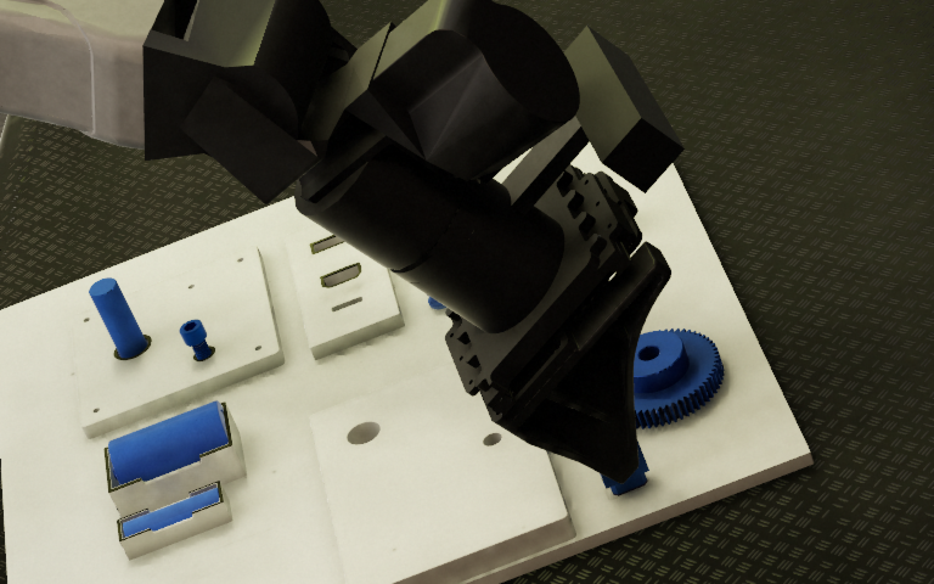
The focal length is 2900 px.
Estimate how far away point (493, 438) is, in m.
1.374
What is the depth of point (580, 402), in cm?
126.5
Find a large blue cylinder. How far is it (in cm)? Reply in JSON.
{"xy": [185, 445], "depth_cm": 142.5}
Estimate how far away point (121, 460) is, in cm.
142.7
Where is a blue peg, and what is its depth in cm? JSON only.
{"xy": [131, 333], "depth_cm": 153.4}
